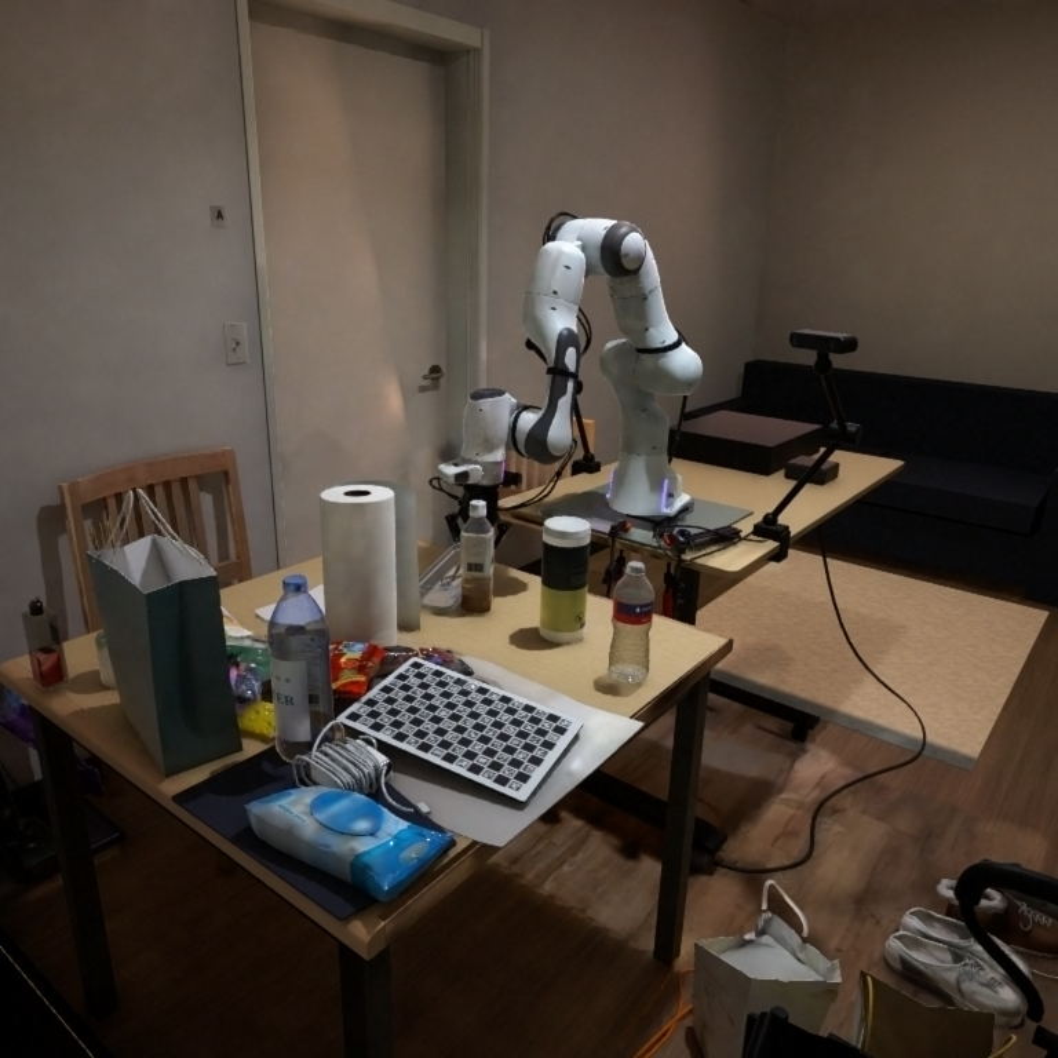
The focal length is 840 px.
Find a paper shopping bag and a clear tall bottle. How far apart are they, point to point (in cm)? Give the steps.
Paper shopping bag: at (166, 602), depth ~ 105.5 cm
Clear tall bottle: at (312, 692), depth ~ 110.6 cm
Gap across the image ~ 20.9 cm
Depth gap = 110.6 - 105.5 = 5.1 cm
Distance = sqrt(gap across the image**2 + depth gap**2) = sqrt(20.9**2 + 5.1**2) = 21.5 cm
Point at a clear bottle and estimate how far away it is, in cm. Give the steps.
Location: (473, 557)
Edge pixels: (477, 516), (477, 613)
Size in the image = 613 - 516 = 97 px
Real size ~ 18.9 cm
Depth = focal length * real size / size in the image = 840 * 18.9 / 97 = 163.7 cm
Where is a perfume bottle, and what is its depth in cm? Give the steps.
Location: (44, 628)
Edge pixels: (35, 596), (53, 688)
Size in the image = sqrt((53 - 35)**2 + (688 - 596)**2) = 94 px
Real size ~ 15.2 cm
Depth = focal length * real size / size in the image = 840 * 15.2 / 94 = 135.8 cm
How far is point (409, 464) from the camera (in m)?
3.168
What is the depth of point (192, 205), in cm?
214.5
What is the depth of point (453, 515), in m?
1.708
